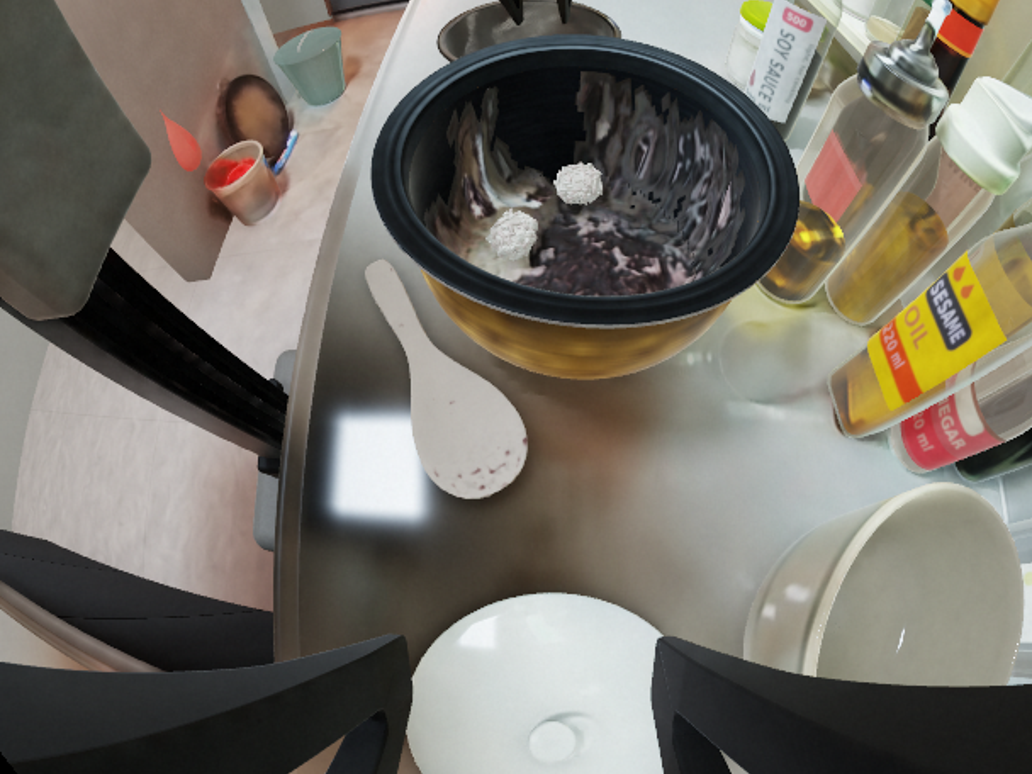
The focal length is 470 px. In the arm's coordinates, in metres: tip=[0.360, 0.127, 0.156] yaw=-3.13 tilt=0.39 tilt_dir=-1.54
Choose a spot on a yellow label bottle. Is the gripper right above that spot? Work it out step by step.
Yellow label bottle: at (1003, 299)
Spot straight below the gripper: (542, 585)
Error right in the picture ~ 0.216 m
Error up in the picture ~ 0.103 m
Picture right, in the arm's axes = (cos(yaw), sin(yaw)) = (cos(-3.13), sin(-3.13)) = (-1.000, -0.012)
Picture up, in the arm's axes = (-sin(yaw), cos(yaw)) = (0.012, -1.000)
Move = error right * picture right + error up * picture up = 0.216 * (-1.000, -0.012) + 0.103 * (0.012, -1.000) = (-0.215, -0.106) m
Target = tip + move = (0.360, 0.127) + (-0.215, -0.106) = (0.145, 0.021) m
Distance to move = sqrt((-0.215)**2 + (-0.106)**2) = 0.240 m
Lined up (within 0.02 m)? 0.240 >= 0.02, so no
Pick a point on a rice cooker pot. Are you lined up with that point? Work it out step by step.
Rice cooker pot: at (426, 192)
Spot straight below the gripper: (542, 585)
Error right in the picture ~ -0.078 m
Error up in the picture ~ 0.243 m
Picture right, in the arm's axes = (cos(yaw), sin(yaw)) = (cos(-3.13), sin(-3.13)) = (-1.000, -0.012)
Picture up, in the arm's axes = (-sin(yaw), cos(yaw)) = (0.012, -1.000)
Move = error right * picture right + error up * picture up = -0.078 * (-1.000, -0.012) + 0.243 * (0.012, -1.000) = (0.081, -0.242) m
Target = tip + move = (0.360, 0.127) + (0.081, -0.242) = (0.441, -0.115) m
Distance to move = sqrt(0.081**2 + (-0.242)**2) = 0.255 m
Lined up (within 0.02 m)? 0.255 >= 0.02, so no
